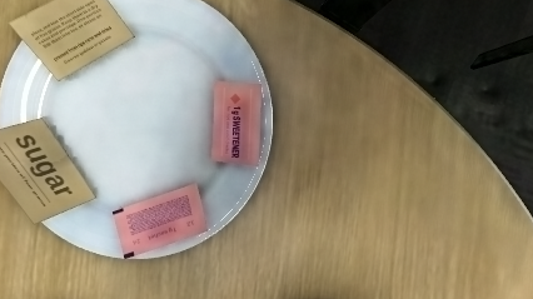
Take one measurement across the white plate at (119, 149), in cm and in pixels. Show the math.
Actual span ≈ 15.1 cm
Edges: (67, 153), (260, 63)
Span in pixels = √((260 - 67)² + (153 - 63)²) = 213 px
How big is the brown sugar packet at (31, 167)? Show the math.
Actual span ≈ 7.0 cm
Edges: (3, 127), (62, 212)
Span in pixels = √((62 - 3)² + (212 - 127)²) = 103 px
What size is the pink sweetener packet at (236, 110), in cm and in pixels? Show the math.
Actual span ≈ 5.6 cm
Edges: (235, 163), (238, 82)
Span in pixels = √((238 - 235)² + (163 - 82)²) = 81 px
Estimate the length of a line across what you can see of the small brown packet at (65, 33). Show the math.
Actual span ≈ 6.2 cm
Edges: (33, 52), (112, 6)
Span in pixels = √((112 - 33)² + (52 - 6)²) = 91 px
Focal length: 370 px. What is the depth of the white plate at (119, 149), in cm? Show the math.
Distance = focal length · actual span / span in pixels = 370 · 15.1 / 213 = 26.2 cm
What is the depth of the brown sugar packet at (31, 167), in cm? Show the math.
Distance = focal length · actual span / span in pixels = 370 · 7.0 / 103 = 25.1 cm
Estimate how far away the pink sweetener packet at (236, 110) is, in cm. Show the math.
Distance = focal length · actual span / span in pixels = 370 · 5.6 / 81 = 25.6 cm
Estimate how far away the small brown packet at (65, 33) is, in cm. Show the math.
Distance = focal length · actual span / span in pixels = 370 · 6.2 / 91 = 25.2 cm
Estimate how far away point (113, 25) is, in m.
0.252
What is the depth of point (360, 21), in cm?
60.7
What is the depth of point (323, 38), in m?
0.264
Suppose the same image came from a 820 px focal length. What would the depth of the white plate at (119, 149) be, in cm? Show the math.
Distance = focal length · actual span / span in pixels = 820 · 15.1 / 213 = 58.1 cm
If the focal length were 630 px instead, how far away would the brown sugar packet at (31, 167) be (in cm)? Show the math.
Distance = focal length · actual span / span in pixels = 630 · 7.0 / 103 = 42.8 cm
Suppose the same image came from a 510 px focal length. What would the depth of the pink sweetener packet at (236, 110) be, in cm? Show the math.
Distance = focal length · actual span / span in pixels = 510 · 5.6 / 81 = 35.3 cm
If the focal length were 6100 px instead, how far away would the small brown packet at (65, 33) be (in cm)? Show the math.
Distance = focal length · actual span / span in pixels = 6100 · 6.2 / 91 = 415.6 cm
